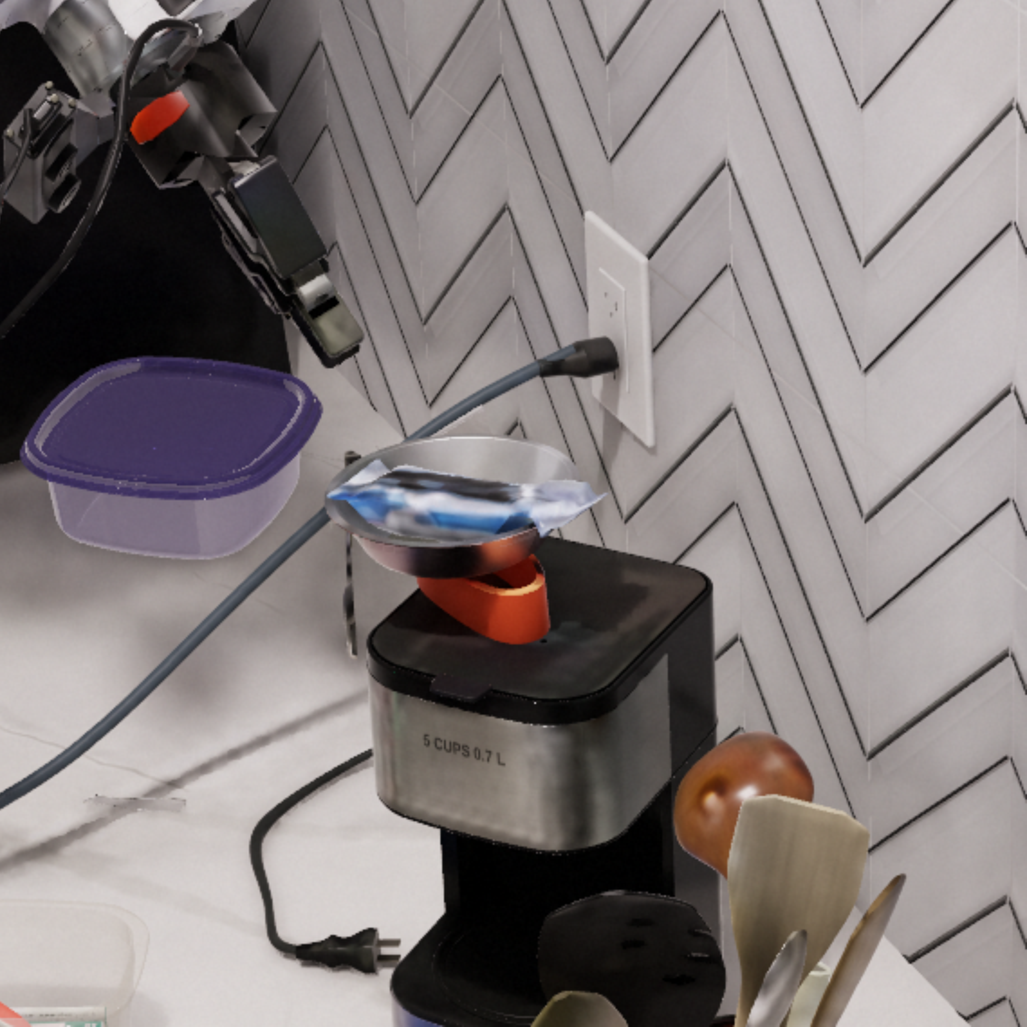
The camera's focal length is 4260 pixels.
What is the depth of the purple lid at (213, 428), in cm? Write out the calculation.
Real size ≈ 18.6 cm
Endpoints: (30, 428), (315, 428)
Size in the image = 315 − 30 = 285 px
Depth = focal length × real size ÷ size in the image = 4260 × 18.6 ÷ 285 = 278.0 cm
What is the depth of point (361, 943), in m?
2.325
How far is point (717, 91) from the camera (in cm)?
227.1
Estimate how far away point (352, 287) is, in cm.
289.6
